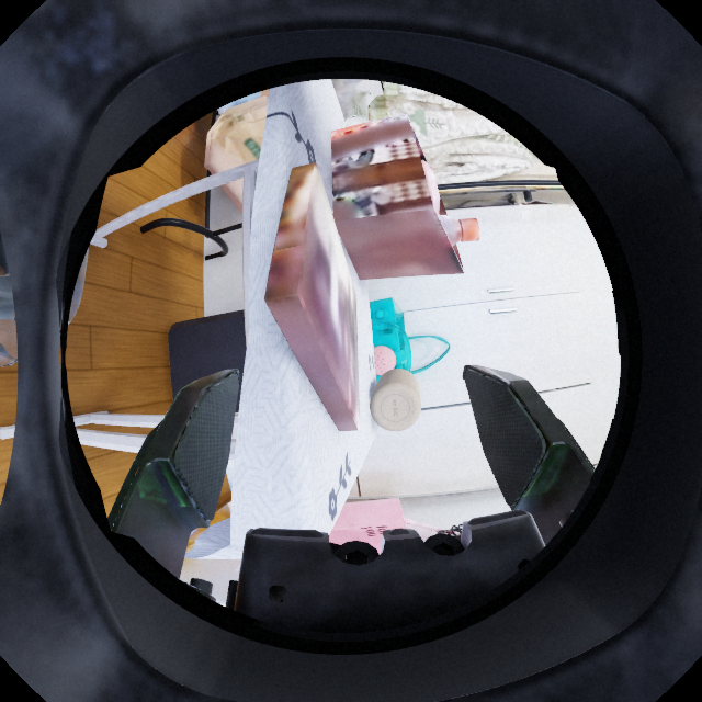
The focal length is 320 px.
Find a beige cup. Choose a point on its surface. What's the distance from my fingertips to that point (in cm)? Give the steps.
Where the fingertips would meet: pixel (355, 376), depth ≈ 11.2 cm
Beige cup: pixel (392, 405), depth ≈ 43.8 cm
Ahead = object depth − fingertip depth = 43.8 − 11.2 = 32.6 cm
Right of the fingertips ≈ 5.6 cm
Down from the fingertips ≈ 6.7 cm
Total distance = √(ahead² + right² + down²) = √(32.6² + 5.6² + 6.7²) = 33.7 cm
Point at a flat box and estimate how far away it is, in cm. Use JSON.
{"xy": [312, 326], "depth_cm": 15.3}
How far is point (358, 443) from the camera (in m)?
0.337
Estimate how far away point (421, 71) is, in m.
0.012
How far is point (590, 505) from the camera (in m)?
0.011
